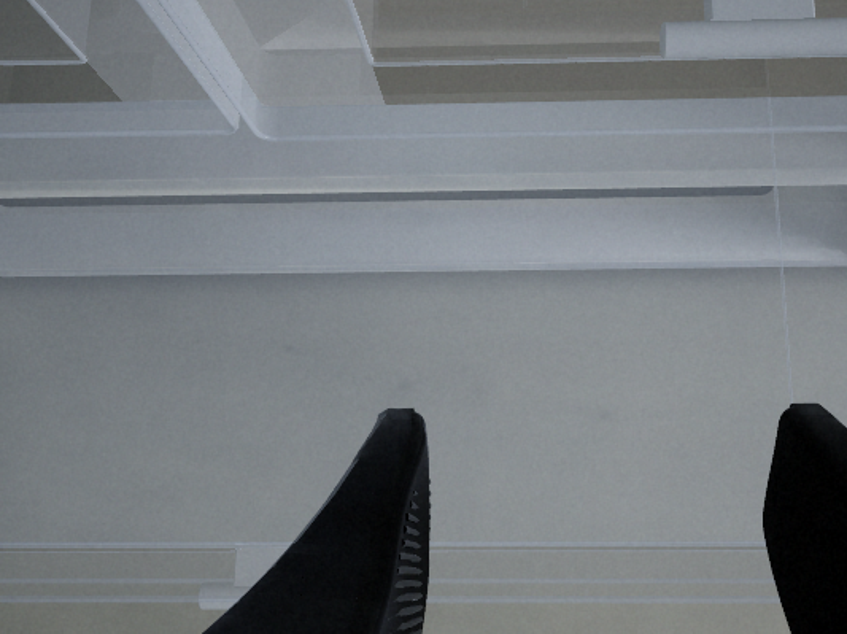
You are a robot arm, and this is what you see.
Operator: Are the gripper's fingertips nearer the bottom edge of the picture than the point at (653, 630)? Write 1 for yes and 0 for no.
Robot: 0
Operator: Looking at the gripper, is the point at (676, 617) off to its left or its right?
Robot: right
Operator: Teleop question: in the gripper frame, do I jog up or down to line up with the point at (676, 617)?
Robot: down
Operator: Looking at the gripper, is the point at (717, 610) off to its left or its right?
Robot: right
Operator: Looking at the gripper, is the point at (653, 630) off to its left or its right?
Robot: right
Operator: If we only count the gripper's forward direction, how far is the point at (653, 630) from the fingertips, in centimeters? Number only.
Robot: 10.1
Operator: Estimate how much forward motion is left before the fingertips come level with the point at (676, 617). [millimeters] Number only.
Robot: 104
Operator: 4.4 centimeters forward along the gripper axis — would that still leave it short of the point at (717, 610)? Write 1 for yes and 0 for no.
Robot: 1
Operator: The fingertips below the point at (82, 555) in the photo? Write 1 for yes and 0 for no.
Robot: 0
